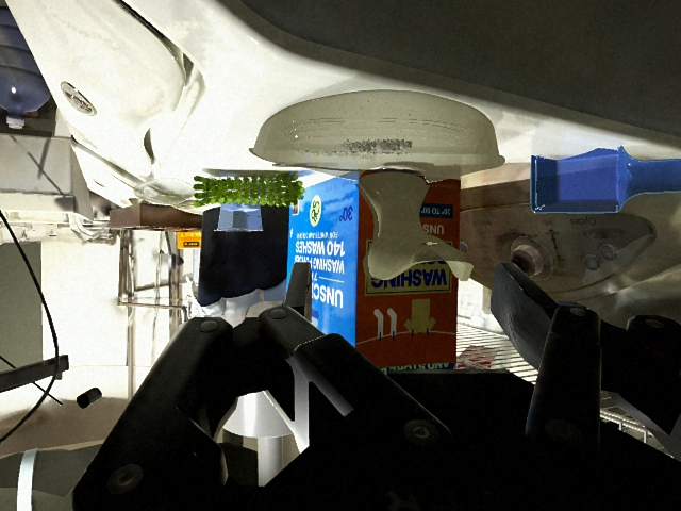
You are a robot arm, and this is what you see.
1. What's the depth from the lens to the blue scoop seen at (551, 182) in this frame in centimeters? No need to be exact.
Close to 44 cm.
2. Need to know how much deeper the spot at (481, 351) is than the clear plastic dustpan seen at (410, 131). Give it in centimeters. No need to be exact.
Around 66 cm, I think.
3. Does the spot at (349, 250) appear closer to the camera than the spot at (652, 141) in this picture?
No
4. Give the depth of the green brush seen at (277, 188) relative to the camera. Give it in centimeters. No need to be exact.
About 55 cm.
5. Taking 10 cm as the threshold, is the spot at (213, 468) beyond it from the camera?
No
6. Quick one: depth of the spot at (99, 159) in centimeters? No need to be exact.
77 cm.
